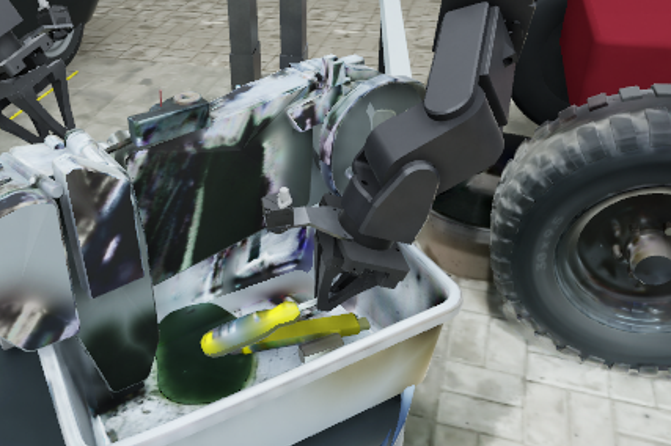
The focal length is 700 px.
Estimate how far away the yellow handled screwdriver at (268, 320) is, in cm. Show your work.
Actual size ~ 12.1 cm
Edge pixels: (202, 348), (315, 302)
Size in pixels = sqrt((315 - 202)**2 + (348 - 302)**2) = 122 px
Depth = focal length * actual size / size in pixels = 700 * 12.1 / 122 = 69.4 cm
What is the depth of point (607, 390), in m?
1.771
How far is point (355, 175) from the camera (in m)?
0.632
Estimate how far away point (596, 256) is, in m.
1.729
